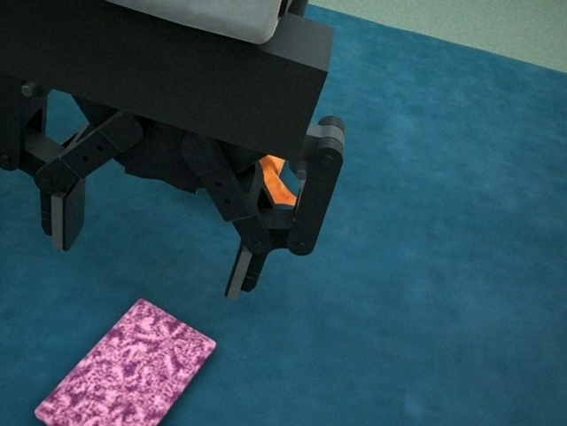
Measure how much further back the spot at pixel [377, 277] is relative to the pink card at [113, 390].
[A] 0.022 metres
[B] 0.011 metres
[C] 0.045 metres
[D] 0.093 metres
-> [D] 0.093 metres
Could you tell me how far apart the spot at pixel [377, 277] and the spot at pixel [126, 248] really are?
[A] 0.178 metres
[B] 0.107 metres
-> [A] 0.178 metres
Camera distance of the spot at pixel [126, 248]?
[A] 0.177 metres
[B] 0.368 metres
-> [B] 0.368 metres
